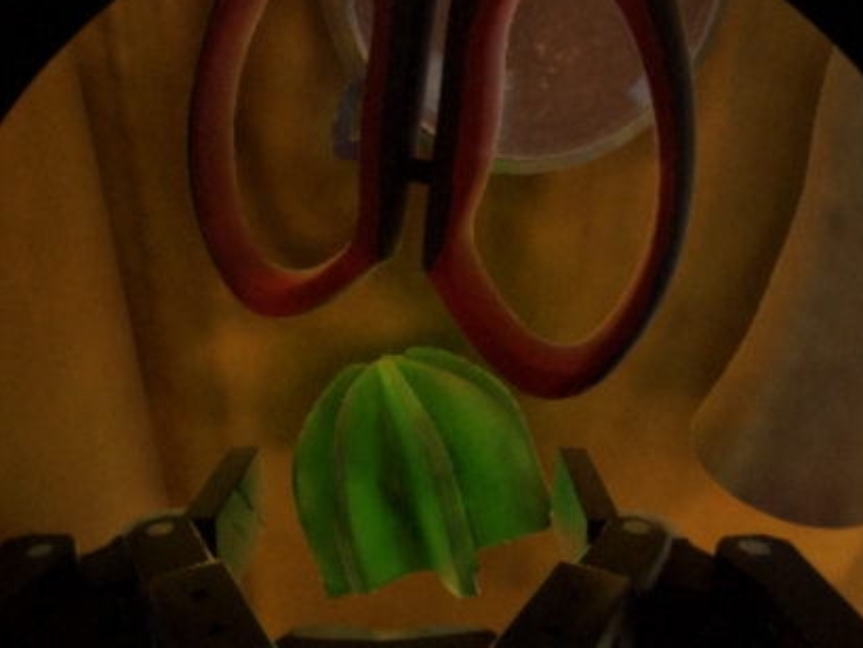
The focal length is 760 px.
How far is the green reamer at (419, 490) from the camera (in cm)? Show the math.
Actual size ≈ 5.4 cm
Edge pixels: (374, 364), (457, 597)
Size in pixels = √((457 − 374)² + (597 − 364)²) = 247 px
Distance = focal length × actual size ÷ size in pixels = 760 × 5.4 ÷ 247 = 16.6 cm
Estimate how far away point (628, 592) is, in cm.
11.0
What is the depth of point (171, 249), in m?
0.18
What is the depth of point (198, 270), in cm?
18.1
